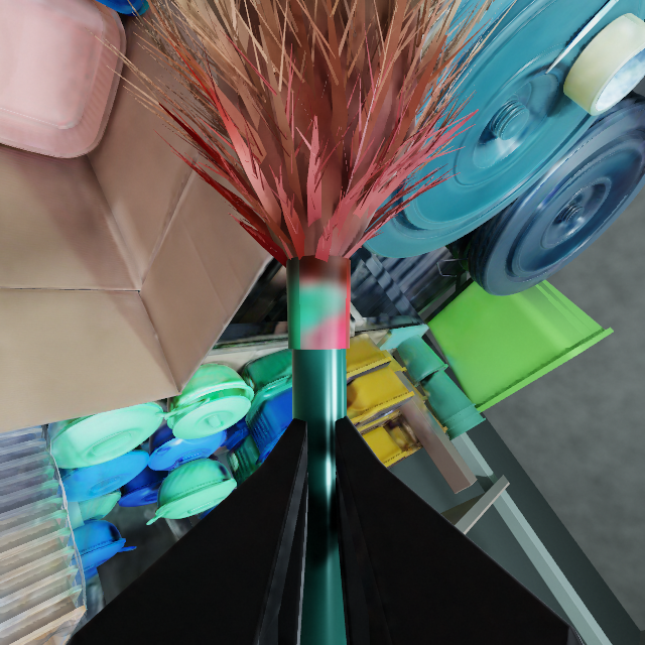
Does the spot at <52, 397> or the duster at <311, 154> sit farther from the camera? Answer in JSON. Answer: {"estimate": "spot at <52, 397>"}
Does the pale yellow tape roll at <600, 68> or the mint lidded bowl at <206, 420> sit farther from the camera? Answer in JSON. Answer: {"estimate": "mint lidded bowl"}
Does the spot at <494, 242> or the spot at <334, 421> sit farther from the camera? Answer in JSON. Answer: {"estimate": "spot at <494, 242>"}
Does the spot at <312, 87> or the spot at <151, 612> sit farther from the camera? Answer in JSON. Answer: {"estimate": "spot at <312, 87>"}
